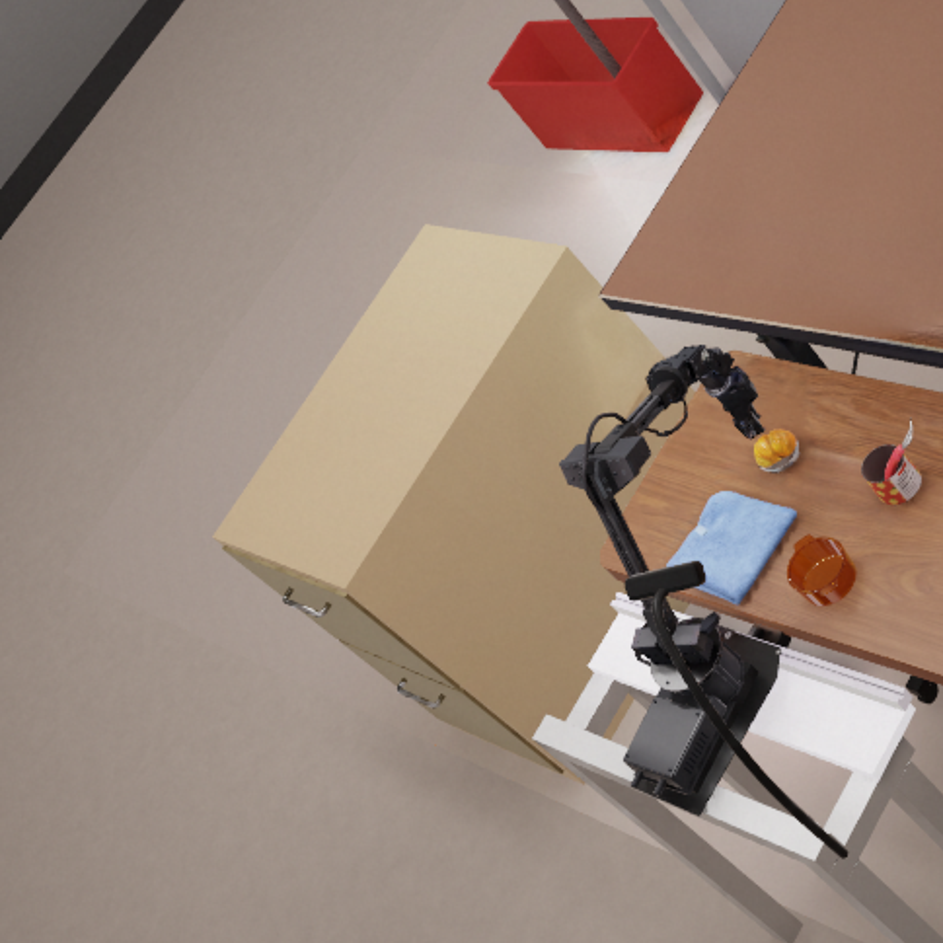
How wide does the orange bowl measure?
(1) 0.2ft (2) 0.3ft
2
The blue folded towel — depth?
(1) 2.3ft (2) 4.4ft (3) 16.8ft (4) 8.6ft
4
